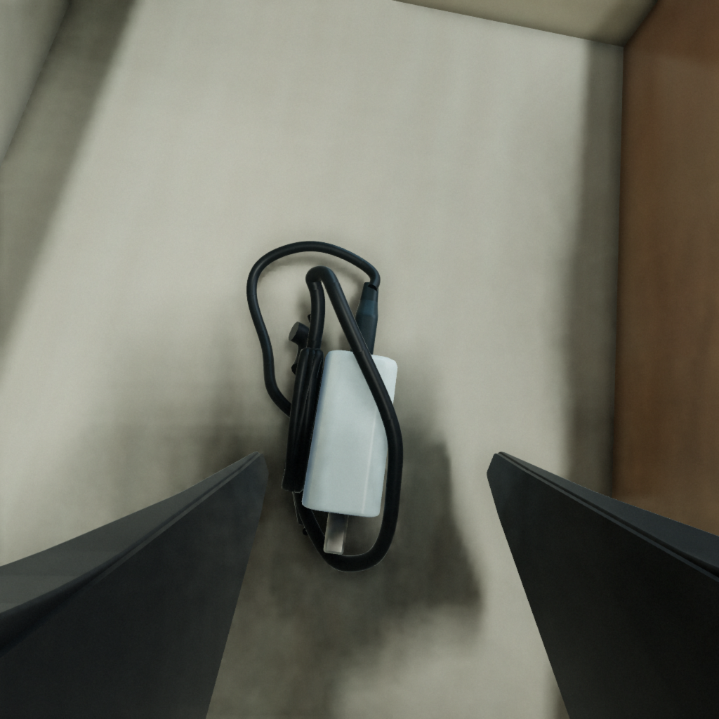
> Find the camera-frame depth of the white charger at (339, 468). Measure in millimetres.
106
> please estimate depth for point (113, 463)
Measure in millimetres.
138
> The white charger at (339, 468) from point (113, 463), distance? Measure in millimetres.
91
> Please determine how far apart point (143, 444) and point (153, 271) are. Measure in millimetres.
69
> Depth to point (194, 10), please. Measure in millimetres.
180
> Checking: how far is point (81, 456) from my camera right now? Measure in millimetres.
137
